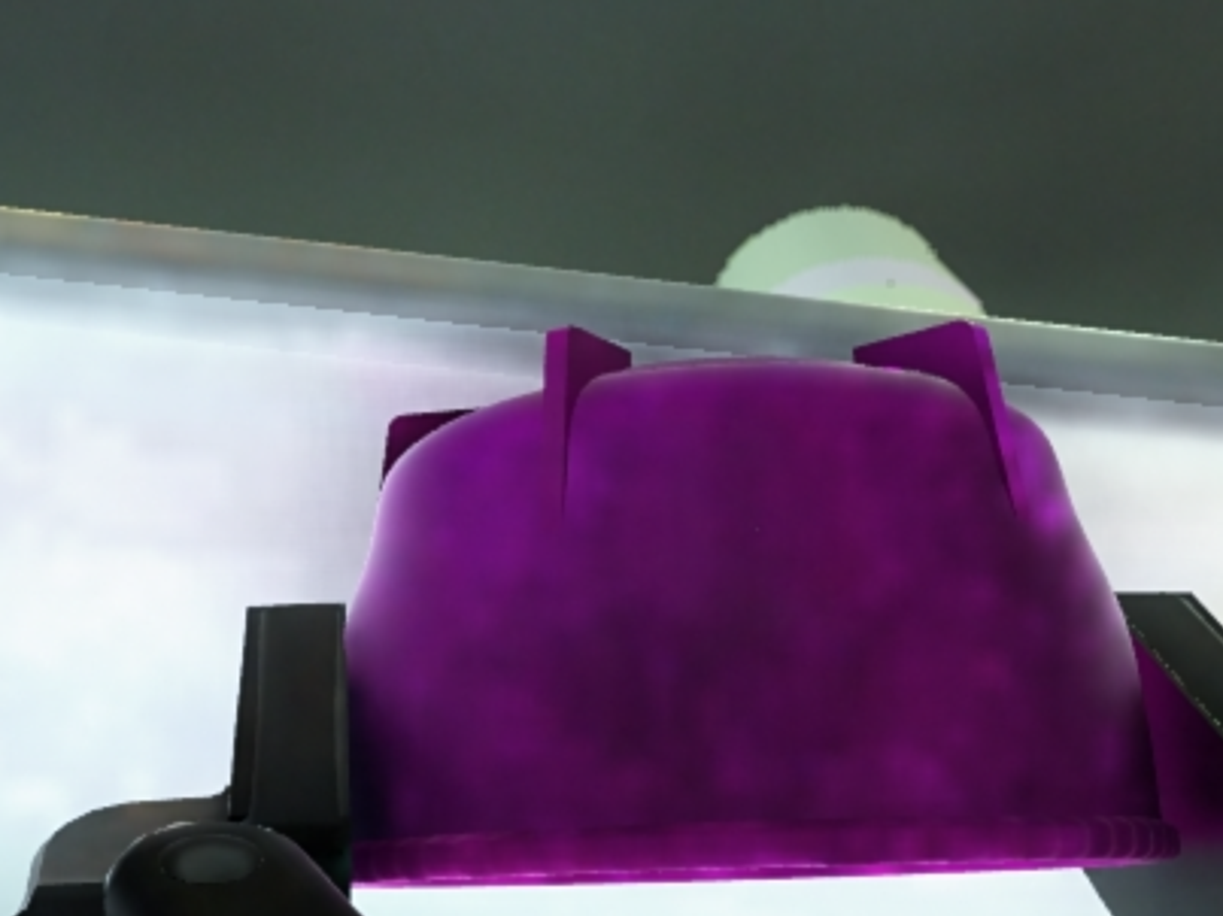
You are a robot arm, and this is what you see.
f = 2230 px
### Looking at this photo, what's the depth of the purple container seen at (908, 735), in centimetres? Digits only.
13.1

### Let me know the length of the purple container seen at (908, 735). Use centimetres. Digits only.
5.0

